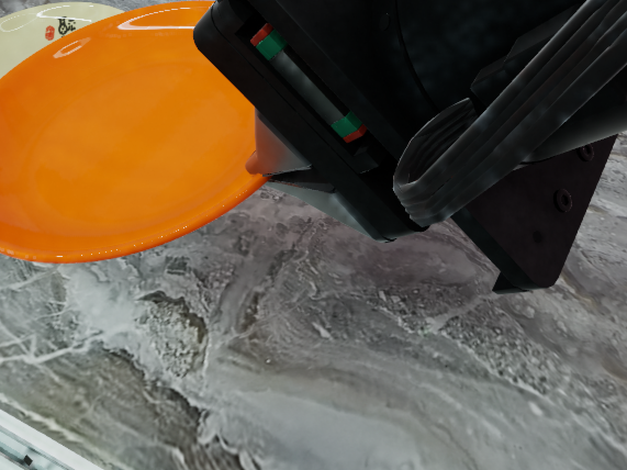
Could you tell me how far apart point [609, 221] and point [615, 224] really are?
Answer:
That's roughly 0.3cm.
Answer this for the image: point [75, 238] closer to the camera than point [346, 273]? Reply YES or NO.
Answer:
YES
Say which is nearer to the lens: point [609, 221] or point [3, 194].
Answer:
Point [3, 194], by the look of it.
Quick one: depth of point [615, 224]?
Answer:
Around 35.6cm.
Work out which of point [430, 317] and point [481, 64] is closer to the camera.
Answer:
The nearer one is point [481, 64].
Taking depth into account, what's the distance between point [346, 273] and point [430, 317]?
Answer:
Just about 5.1cm.
